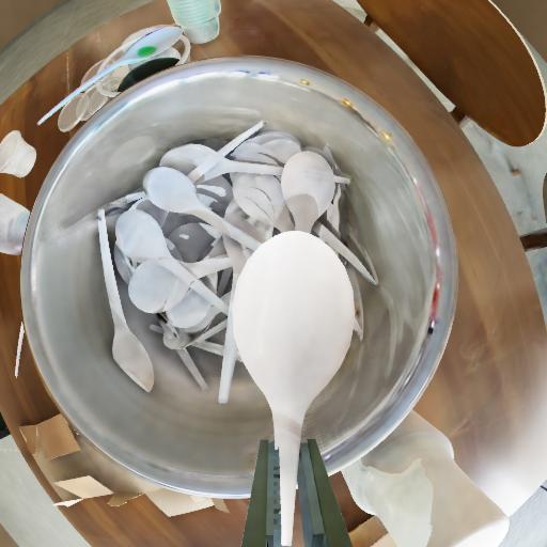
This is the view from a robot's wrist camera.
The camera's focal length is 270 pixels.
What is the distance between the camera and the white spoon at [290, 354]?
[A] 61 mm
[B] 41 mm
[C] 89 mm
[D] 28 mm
C

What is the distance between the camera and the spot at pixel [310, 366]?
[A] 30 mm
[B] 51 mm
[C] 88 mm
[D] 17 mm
C

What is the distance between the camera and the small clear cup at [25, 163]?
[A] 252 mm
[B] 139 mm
A

